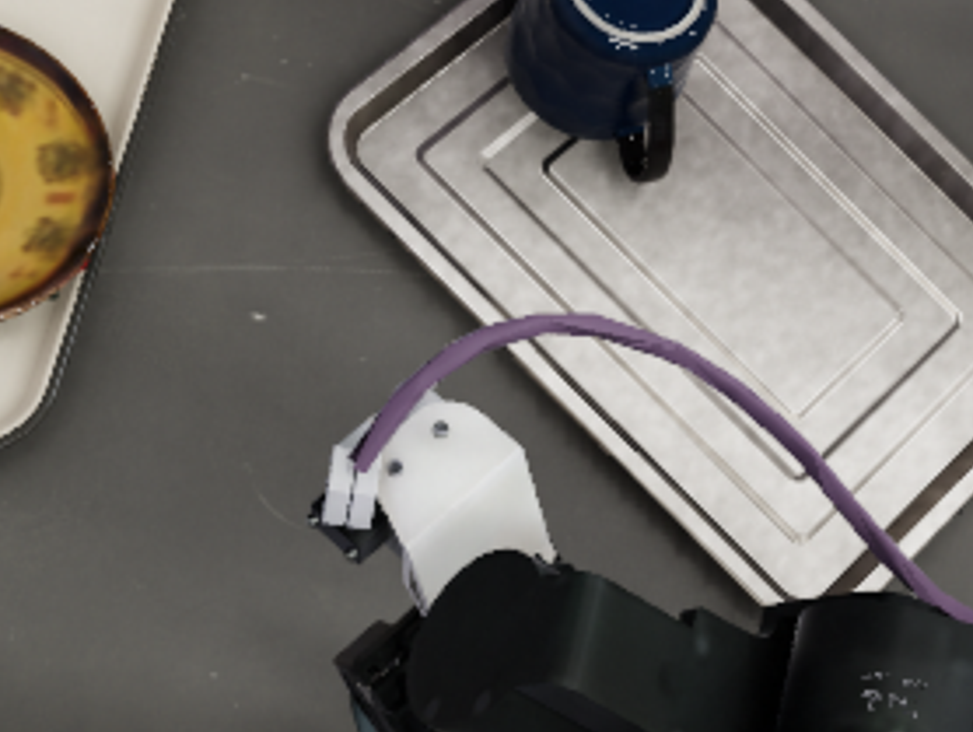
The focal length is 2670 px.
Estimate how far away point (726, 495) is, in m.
1.265
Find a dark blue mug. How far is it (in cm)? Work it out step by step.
Position in the image: (621, 8)
Edges: (515, 8), (692, 62)
Size in pixels = √((692 - 515)² + (62 - 8)²) = 185 px
Physical size ≈ 9.1 cm
Distance = focal length · physical size / size in pixels = 2670 · 9.1 / 185 = 131.3 cm
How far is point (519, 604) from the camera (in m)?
0.762
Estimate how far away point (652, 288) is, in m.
1.294
